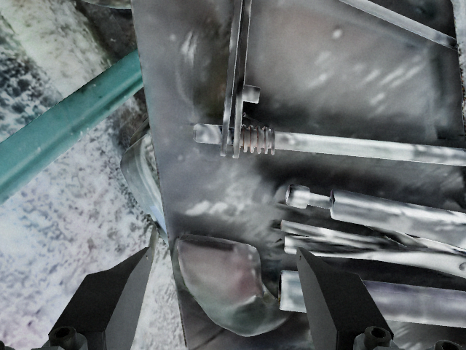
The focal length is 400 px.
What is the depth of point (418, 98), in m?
0.238
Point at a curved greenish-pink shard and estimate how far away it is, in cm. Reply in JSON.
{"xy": [231, 298], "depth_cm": 27.8}
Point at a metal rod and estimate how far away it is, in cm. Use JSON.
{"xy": [327, 146], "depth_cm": 23.8}
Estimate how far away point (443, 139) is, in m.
0.248
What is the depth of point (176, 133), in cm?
26.2
